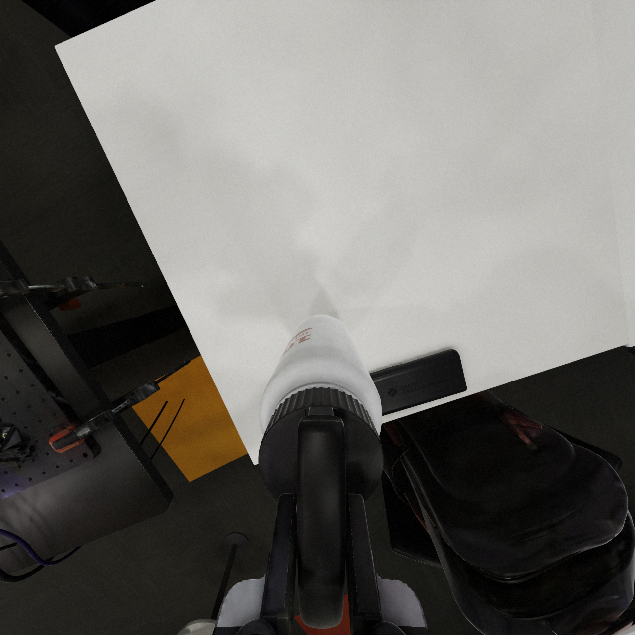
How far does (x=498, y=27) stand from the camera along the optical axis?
343mm

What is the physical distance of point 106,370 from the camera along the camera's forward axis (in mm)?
1195

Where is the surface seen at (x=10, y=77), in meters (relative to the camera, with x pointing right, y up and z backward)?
(-1.256, 0.983, -0.947)

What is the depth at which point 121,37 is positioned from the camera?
0.34 m

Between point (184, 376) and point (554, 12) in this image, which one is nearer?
point (554, 12)

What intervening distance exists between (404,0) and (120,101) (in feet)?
1.47

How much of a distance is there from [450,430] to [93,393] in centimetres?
62.8

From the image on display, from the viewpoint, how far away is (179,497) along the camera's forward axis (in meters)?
1.35

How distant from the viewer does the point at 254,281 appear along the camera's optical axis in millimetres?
408

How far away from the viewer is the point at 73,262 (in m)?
1.09

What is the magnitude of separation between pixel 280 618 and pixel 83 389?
449 mm

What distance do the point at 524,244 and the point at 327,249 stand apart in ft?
1.12

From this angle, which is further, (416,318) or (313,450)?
(416,318)

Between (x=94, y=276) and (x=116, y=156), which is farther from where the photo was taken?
(x=94, y=276)

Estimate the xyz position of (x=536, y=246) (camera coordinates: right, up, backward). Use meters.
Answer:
(0.380, 0.123, -0.402)

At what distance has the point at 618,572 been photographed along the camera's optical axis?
296mm

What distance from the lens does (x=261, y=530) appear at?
1407mm
